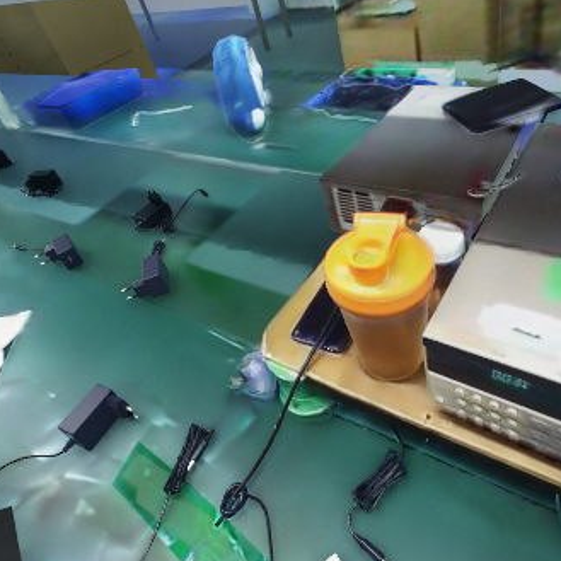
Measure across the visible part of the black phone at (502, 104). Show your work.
Real span ≈ 14.2 cm
Edge pixels: (453, 119), (547, 91)
Apparent span = √((547 − 453)² + (119 − 91)²) = 98 px
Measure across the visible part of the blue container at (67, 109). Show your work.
Real span ≈ 40.0 cm
Edge pixels: (31, 125), (139, 73)
Apparent span = √((139 − 31)² + (125 − 73)²) = 120 px
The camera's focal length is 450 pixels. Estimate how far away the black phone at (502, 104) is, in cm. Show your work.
Depth = focal length × real span / apparent span = 450 × 14.2 / 98 = 65.2 cm
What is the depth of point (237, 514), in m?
0.447
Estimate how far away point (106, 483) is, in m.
0.497
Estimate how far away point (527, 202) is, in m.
0.457
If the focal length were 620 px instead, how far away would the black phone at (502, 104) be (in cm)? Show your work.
Depth = focal length × real span / apparent span = 620 × 14.2 / 98 = 89.8 cm
